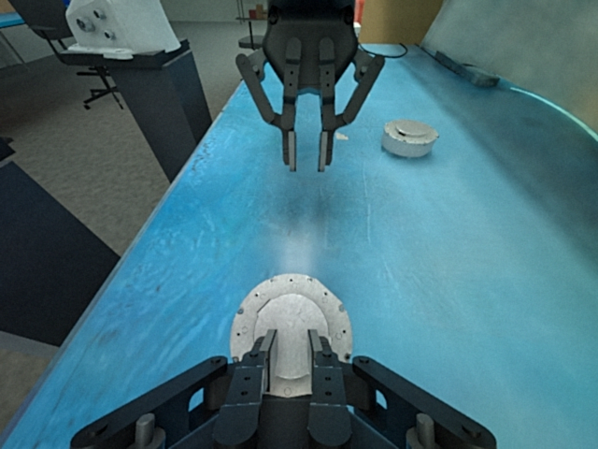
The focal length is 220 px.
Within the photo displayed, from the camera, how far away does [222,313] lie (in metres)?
0.230

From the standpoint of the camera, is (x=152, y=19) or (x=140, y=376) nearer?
(x=140, y=376)

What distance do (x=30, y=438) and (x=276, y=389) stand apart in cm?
19.6

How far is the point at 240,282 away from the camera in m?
0.253

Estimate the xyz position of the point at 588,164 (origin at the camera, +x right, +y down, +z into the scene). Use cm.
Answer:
(54.2, -11.3, 41.1)

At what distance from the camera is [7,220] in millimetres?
235

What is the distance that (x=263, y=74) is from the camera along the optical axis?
20.1cm

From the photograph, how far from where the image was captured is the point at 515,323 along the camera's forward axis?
225mm

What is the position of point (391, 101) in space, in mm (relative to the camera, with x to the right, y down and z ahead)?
(257, -340, 607)

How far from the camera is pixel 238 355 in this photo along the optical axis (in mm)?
166

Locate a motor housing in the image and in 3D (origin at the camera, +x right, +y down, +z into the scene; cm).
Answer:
(411,133), at (20.3, -16.4, 39.6)

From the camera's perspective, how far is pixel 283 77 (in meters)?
0.196

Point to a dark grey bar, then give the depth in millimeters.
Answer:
(477, 79), 677 millimeters

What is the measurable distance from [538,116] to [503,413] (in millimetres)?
707

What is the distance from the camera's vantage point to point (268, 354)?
0.408ft

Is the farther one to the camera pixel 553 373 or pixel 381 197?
pixel 381 197

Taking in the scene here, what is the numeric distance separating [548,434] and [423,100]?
690mm

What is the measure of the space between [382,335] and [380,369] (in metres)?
0.128
